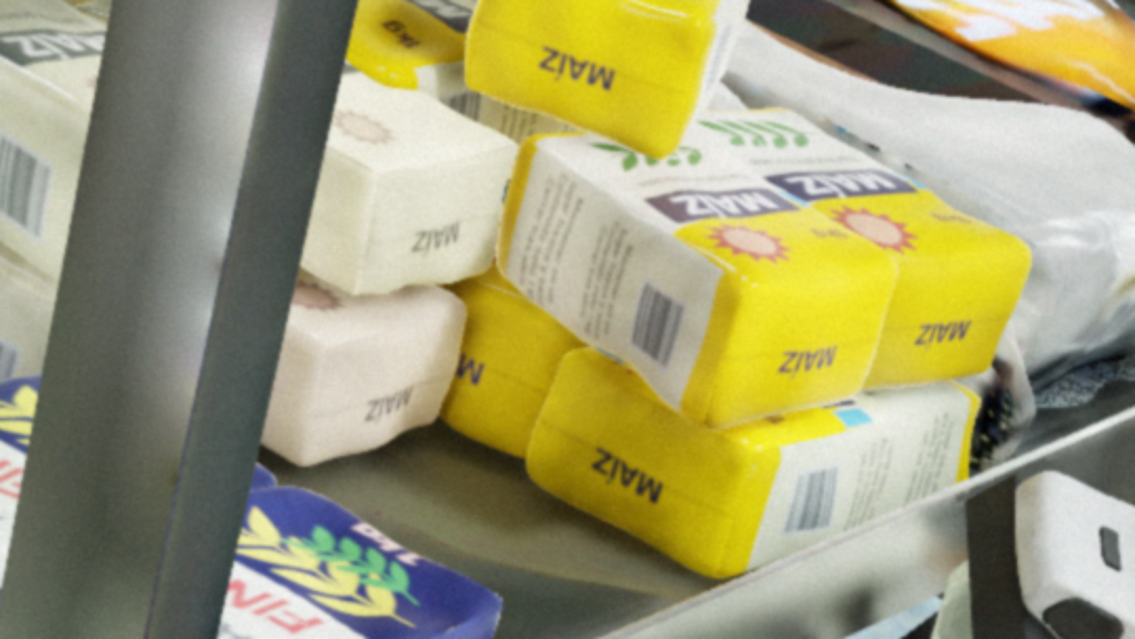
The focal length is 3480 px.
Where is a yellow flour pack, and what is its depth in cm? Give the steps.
Location: (608, 253)
Edges: (515, 167), (863, 383)
Size in the image = √((863 − 515)² + (383 − 167)²) = 410 px
Physical size ≈ 16.9 cm
Distance = focal length × physical size / size in the image = 3480 × 16.9 / 410 = 143.4 cm
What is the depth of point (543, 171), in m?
1.413
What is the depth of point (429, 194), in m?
1.380
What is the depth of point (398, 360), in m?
1.400
